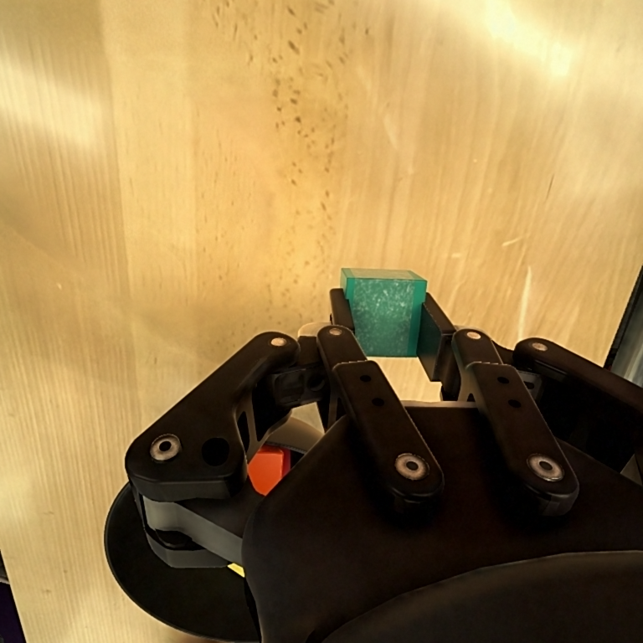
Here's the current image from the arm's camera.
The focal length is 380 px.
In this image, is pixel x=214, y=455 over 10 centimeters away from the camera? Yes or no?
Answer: no
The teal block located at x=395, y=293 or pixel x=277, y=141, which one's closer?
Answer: the teal block located at x=395, y=293
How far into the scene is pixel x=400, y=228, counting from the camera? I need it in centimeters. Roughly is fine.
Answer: approx. 23 centimeters
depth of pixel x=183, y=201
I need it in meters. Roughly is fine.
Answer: approx. 0.22 meters
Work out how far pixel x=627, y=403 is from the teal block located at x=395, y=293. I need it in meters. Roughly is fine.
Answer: approx. 0.08 meters
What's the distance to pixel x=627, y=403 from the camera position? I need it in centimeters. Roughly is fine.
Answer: approx. 9 centimeters
